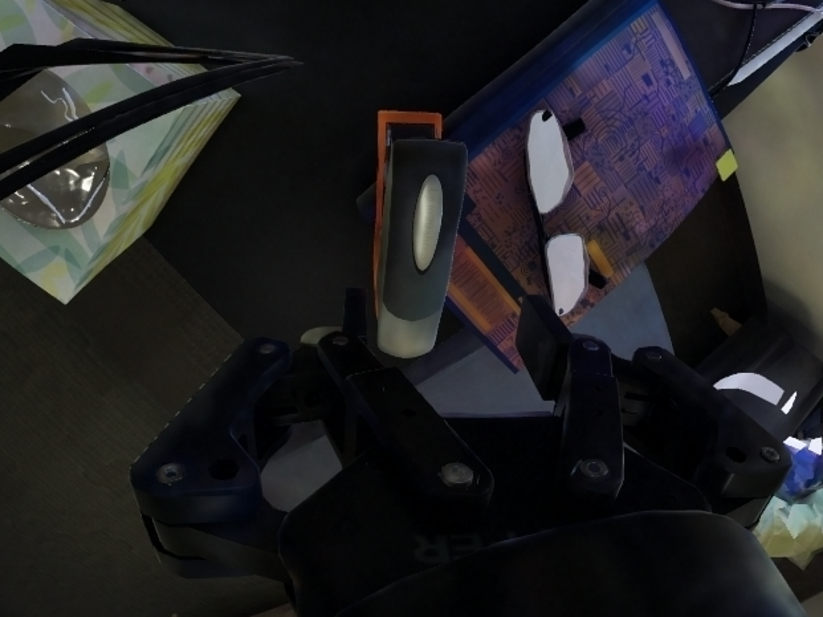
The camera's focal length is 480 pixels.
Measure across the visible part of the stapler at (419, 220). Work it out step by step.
Real span ≈ 12.9 cm
Edge pixels: (416, 356), (423, 112)
Span in the image = √((423 - 416)² + (356 - 112)²) = 244 px
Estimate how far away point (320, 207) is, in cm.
32.6
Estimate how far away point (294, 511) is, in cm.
7.3
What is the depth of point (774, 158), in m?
0.792
